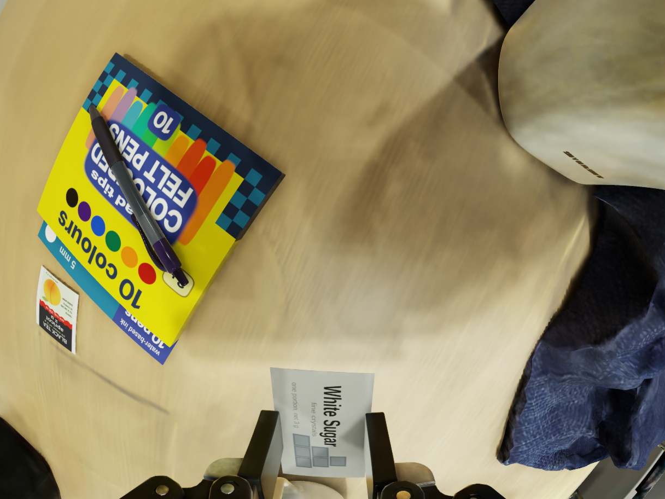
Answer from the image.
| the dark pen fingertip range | 0.150 m |
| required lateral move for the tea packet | Left |
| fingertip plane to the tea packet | 0.083 m |
